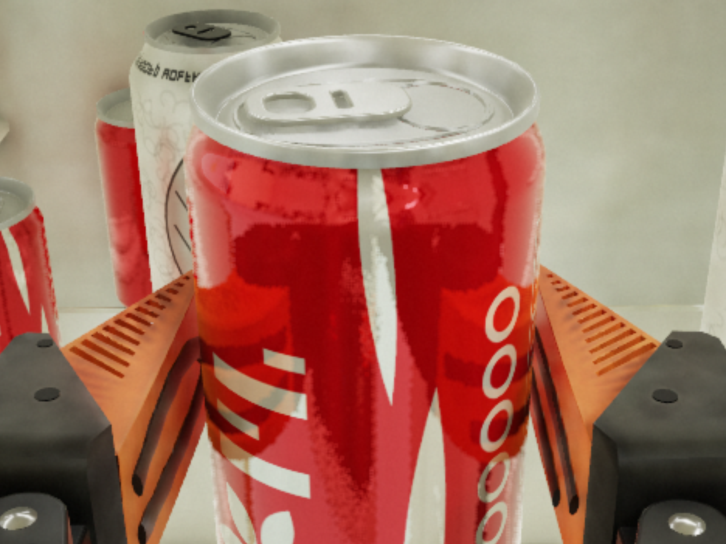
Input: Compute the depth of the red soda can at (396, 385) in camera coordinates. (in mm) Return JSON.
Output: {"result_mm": 167}
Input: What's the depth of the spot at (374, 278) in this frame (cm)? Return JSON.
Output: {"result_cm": 15.9}
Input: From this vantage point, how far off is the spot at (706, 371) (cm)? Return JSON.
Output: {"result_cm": 16.1}
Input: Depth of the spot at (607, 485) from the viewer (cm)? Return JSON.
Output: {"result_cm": 14.7}
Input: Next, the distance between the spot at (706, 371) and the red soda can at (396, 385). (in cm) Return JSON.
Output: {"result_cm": 4.4}
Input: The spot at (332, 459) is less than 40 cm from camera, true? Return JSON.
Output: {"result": true}
